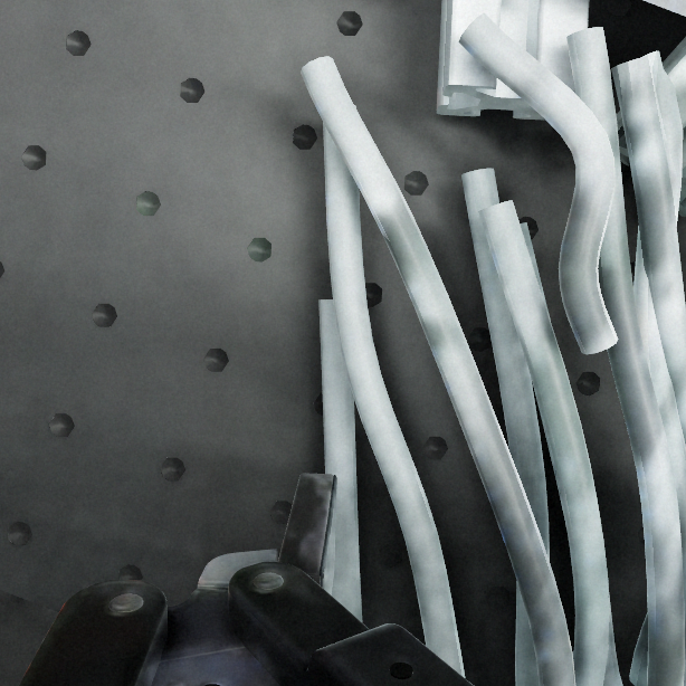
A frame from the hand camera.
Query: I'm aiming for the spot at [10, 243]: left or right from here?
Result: Left
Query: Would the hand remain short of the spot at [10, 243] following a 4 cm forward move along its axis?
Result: No
